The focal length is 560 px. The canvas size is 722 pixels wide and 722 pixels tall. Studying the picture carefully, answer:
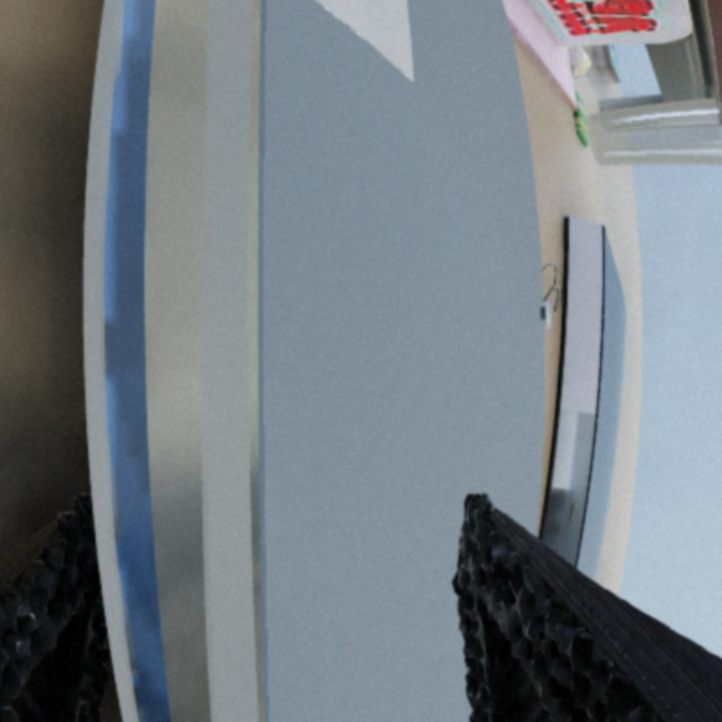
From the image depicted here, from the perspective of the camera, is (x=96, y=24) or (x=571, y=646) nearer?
(x=571, y=646)

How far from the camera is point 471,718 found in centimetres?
8.1

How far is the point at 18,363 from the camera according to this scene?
3.53 inches

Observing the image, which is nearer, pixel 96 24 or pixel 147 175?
pixel 147 175

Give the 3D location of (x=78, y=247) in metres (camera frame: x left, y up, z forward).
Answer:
(0.055, 0.024, 0.100)

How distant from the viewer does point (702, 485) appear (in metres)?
1.529

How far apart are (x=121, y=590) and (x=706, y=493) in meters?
1.875

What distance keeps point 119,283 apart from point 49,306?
0.140 feet

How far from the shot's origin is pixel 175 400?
65 mm

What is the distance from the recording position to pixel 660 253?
1.620m

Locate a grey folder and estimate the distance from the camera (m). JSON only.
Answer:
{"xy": [268, 571], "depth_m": 0.072}

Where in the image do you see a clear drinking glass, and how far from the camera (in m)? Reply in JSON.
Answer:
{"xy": [693, 144], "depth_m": 0.421}

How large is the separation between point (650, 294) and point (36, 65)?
1.851 m

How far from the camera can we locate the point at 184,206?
0.066m

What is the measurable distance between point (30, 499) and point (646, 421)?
6.068ft

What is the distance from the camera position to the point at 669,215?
159.7 cm

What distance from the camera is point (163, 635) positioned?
0.062 meters

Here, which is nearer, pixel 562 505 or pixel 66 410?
pixel 66 410

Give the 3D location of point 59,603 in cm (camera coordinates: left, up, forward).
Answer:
(4.3, -3.4, 6.7)
